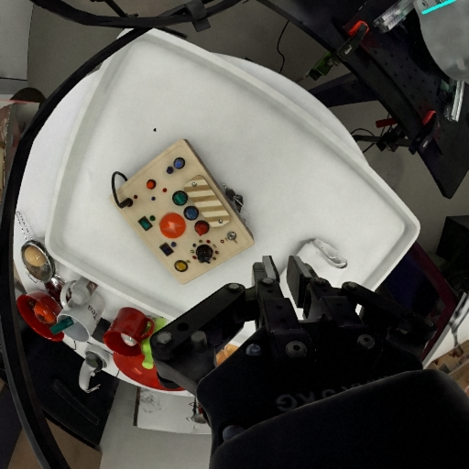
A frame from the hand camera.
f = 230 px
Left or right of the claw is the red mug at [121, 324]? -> Left
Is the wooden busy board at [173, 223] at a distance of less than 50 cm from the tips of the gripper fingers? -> Yep
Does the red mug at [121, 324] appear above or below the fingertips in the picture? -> Below
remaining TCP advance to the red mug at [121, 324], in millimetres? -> About 180 mm
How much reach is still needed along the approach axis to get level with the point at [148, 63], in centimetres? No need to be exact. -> About 18 cm
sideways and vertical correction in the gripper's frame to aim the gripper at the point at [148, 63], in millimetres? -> Left 163 mm and up 239 mm
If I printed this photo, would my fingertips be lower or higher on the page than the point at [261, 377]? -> Higher
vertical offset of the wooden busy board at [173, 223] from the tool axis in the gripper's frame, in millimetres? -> Down 14 mm
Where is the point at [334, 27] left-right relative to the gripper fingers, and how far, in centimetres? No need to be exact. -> Right 12 cm
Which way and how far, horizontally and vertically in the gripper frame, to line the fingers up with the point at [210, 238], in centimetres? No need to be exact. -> Left 7 cm and down 4 cm
